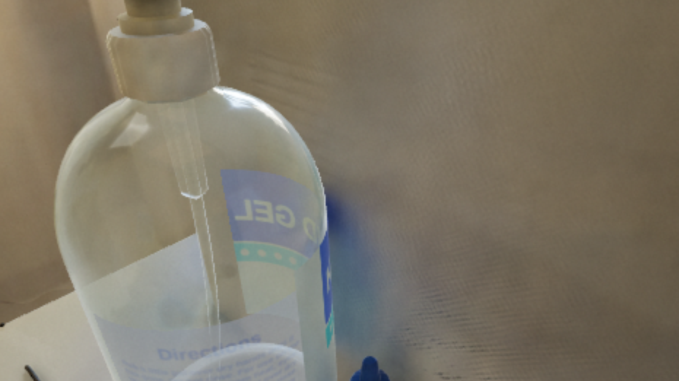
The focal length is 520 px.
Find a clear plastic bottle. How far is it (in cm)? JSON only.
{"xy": [193, 292], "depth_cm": 15.9}
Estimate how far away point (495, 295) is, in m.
0.180
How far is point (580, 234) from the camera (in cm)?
14.8
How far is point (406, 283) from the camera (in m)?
0.211
